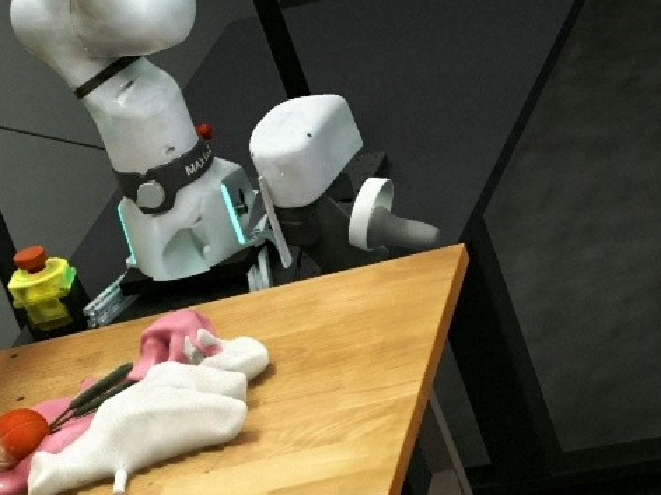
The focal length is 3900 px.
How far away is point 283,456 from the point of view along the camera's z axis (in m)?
4.105

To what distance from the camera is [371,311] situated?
14.355 feet

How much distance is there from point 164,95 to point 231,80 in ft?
2.763

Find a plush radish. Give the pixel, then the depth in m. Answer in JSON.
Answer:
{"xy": [3, 456], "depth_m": 4.231}

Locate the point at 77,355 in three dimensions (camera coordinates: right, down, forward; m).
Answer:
(-0.293, 0.126, 4.535)

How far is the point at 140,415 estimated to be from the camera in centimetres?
417.8

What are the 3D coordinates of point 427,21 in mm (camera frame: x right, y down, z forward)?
(137, -318, 5491)

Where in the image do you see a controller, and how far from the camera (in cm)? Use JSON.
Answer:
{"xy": [381, 225], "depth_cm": 458.3}

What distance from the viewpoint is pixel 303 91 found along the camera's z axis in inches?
198.03

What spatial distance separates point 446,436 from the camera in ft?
14.795

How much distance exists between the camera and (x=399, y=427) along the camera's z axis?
13.378ft

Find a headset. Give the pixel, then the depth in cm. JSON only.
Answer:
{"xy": [300, 168], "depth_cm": 457.8}

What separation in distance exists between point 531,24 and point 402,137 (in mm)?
342

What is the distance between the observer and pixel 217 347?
4.301 metres

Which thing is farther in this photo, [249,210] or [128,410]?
[249,210]

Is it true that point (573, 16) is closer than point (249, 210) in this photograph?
No

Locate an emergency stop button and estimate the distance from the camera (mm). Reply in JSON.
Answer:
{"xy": [44, 304], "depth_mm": 4833}

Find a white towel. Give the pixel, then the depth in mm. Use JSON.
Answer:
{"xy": [214, 399], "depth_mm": 4175}

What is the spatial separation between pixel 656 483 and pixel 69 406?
166.9 cm

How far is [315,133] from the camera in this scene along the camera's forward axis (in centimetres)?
459.4

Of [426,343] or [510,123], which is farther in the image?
[510,123]

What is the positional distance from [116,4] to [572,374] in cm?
177.3
